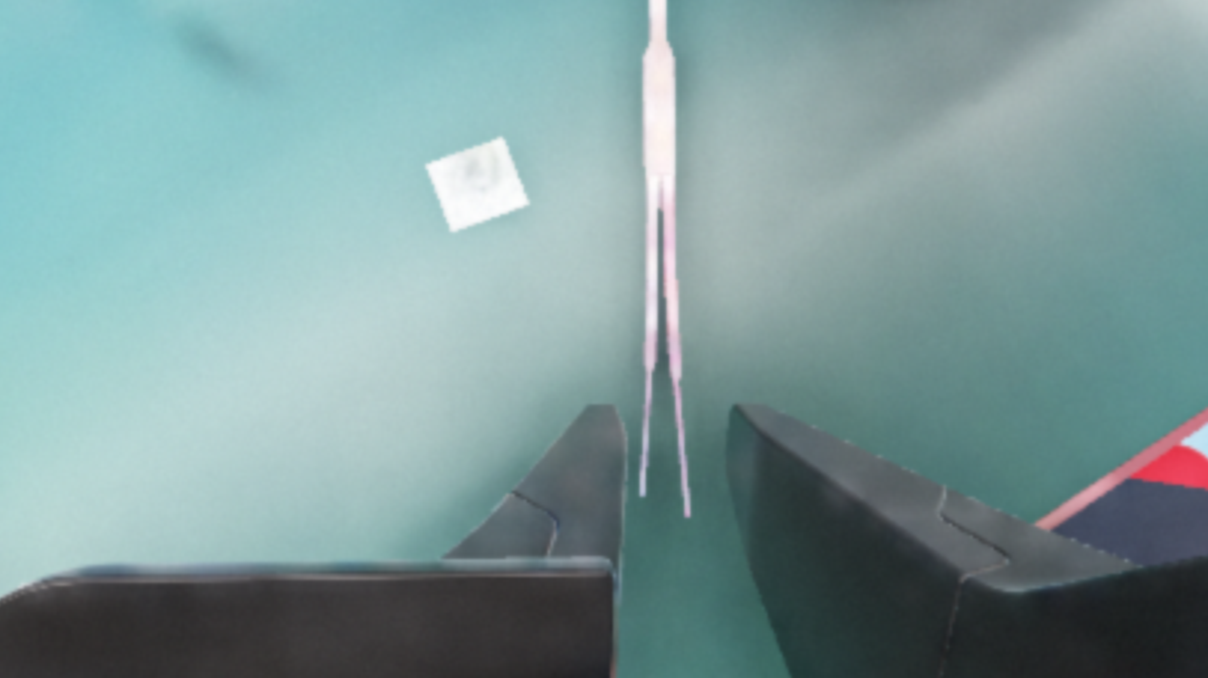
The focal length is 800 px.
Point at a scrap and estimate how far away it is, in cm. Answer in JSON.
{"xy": [483, 197], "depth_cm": 12.6}
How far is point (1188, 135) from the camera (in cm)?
13.6
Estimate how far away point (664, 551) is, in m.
0.126
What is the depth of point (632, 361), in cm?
12.8
